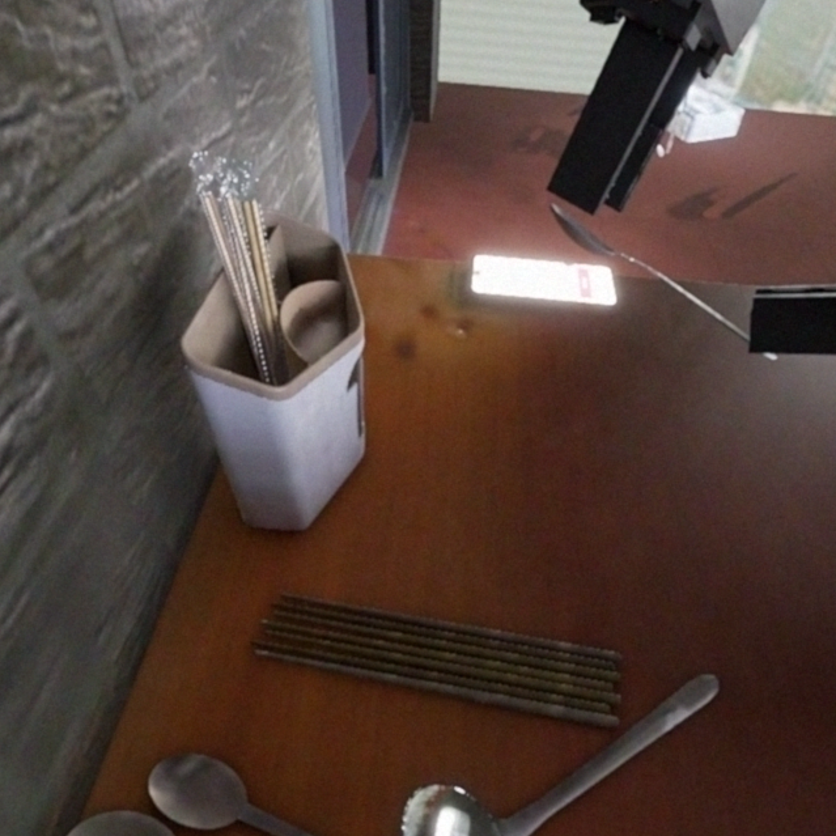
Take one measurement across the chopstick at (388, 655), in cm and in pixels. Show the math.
True size ~ 22.3 cm
Edge pixels: (264, 631), (619, 700)
Apparent size = sqrt((619 - 264)**2 + (700 - 631)**2) = 362 px
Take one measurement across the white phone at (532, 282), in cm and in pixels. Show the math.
True size ~ 15.8 cm
Edge pixels: (469, 276), (616, 290)
Apparent size = sqrt((616 - 469)**2 + (290 - 276)**2) = 148 px
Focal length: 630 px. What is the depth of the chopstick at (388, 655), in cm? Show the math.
Distance = focal length * true size / apparent size = 630 * 22.3 / 362 = 38.8 cm
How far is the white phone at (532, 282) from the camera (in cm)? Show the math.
Distance = focal length * true size / apparent size = 630 * 15.8 / 148 = 67.3 cm
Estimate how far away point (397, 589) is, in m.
0.426
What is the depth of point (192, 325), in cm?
34.8
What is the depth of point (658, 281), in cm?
71.1
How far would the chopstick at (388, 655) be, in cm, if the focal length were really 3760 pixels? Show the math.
Distance = focal length * true size / apparent size = 3760 * 22.3 / 362 = 231.6 cm
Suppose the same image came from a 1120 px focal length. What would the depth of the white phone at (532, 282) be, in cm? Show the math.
Distance = focal length * true size / apparent size = 1120 * 15.8 / 148 = 119.6 cm
